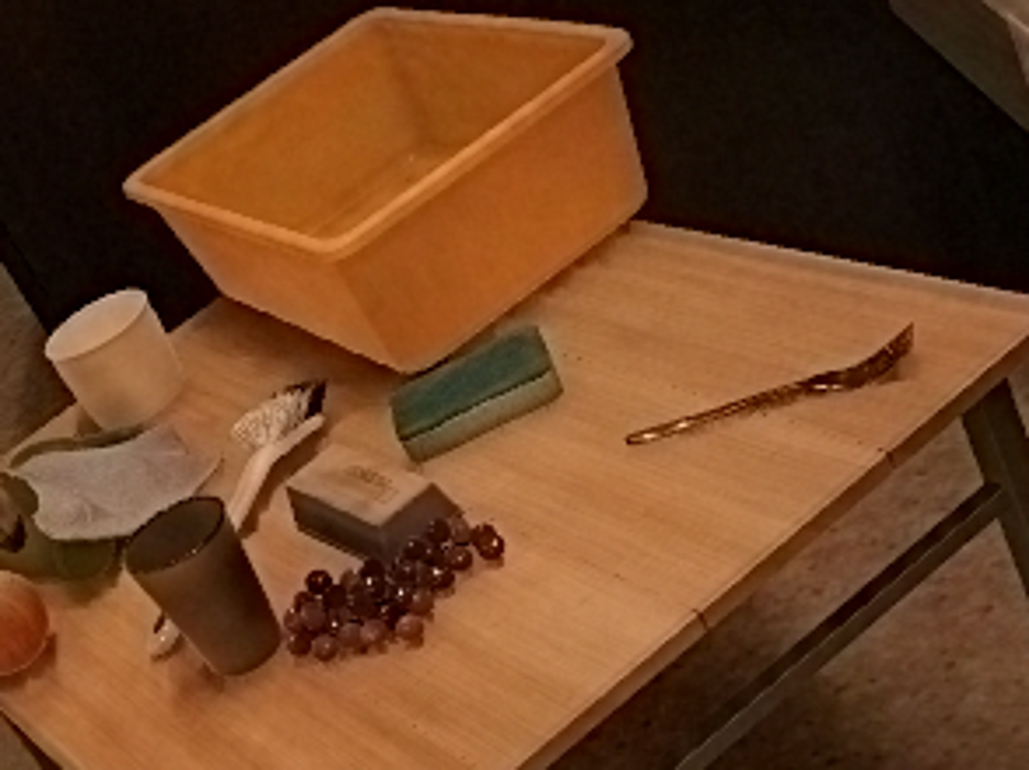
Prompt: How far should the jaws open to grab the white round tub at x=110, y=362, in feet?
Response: 0.3

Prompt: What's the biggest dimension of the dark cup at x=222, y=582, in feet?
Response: 0.4

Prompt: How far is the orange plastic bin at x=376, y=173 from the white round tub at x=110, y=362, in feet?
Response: 1.1

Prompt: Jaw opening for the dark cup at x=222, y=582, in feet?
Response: 0.2

